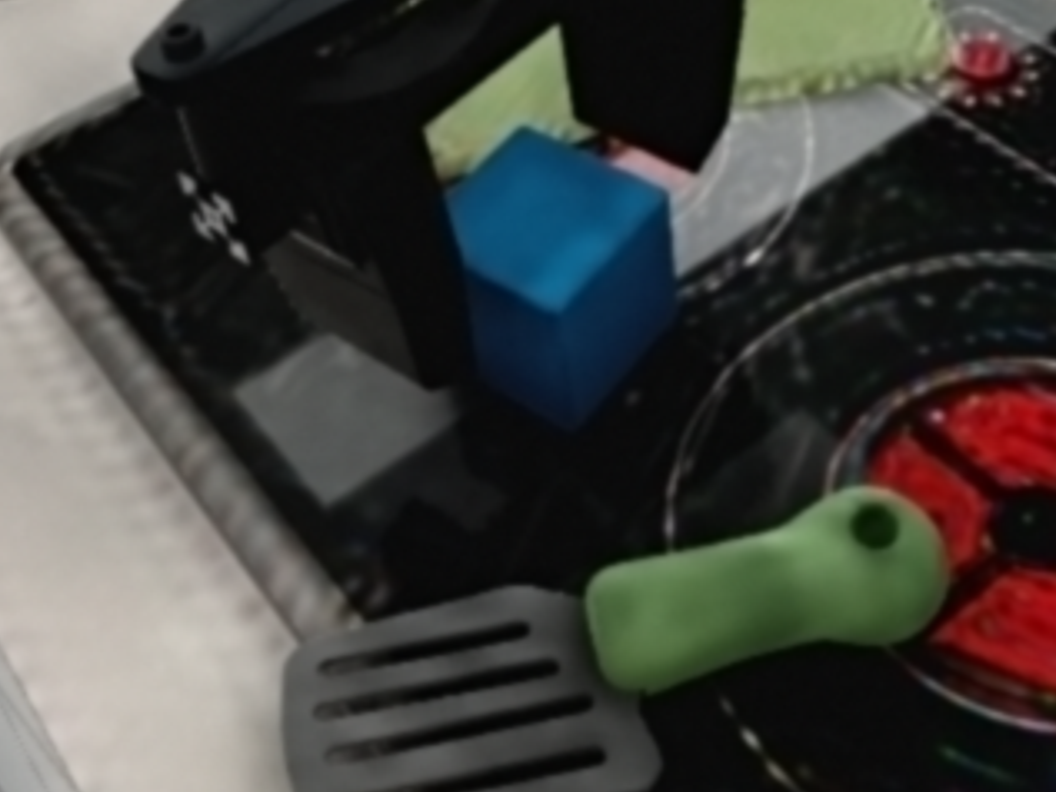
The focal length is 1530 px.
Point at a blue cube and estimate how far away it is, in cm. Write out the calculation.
Location: (554, 224)
Opposite edges: (486, 384), (613, 166)
Apparent span = √((613 − 486)² + (384 − 166)²) = 252 px
Actual span ≈ 4.1 cm
Distance = focal length × actual span / apparent span = 1530 × 4.1 / 252 = 24.9 cm
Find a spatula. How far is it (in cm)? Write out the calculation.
Location: (854, 570)
Opposite edges: (286, 769), (949, 585)
Apparent span = √((949 − 286)² + (769 − 585)²) = 688 px
Actual span ≈ 8.9 cm
Distance = focal length × actual span / apparent span = 1530 × 8.9 / 688 = 19.8 cm
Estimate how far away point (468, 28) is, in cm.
18.3
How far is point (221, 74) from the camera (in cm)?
16.8
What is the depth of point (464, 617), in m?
0.21
